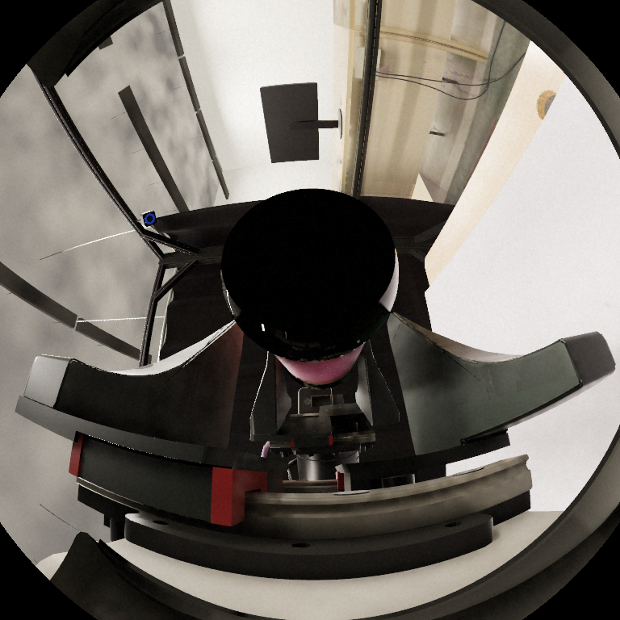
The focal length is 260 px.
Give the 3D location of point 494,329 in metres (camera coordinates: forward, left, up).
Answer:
(0.356, -0.308, -0.033)

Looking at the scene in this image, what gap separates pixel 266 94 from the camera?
1089mm

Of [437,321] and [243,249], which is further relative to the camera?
[437,321]

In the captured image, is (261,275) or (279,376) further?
(279,376)

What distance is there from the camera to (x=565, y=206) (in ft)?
0.583

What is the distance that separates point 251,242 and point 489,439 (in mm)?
106

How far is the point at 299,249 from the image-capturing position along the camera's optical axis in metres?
0.082

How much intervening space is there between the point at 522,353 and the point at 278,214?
387 mm

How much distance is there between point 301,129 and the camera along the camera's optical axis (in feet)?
4.308

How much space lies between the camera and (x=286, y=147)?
1424 mm

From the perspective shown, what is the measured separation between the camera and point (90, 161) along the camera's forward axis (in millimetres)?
748

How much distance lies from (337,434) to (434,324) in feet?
1.678

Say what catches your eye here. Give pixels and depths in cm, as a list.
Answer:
- soy sauce bottle (293, 290): 7.6 cm

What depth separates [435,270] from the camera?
615 mm

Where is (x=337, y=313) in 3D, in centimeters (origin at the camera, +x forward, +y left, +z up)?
(7.3, -0.8, -0.1)

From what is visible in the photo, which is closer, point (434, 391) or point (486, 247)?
point (434, 391)

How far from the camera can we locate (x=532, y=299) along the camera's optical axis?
0.861 feet

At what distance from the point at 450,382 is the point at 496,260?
0.381 meters
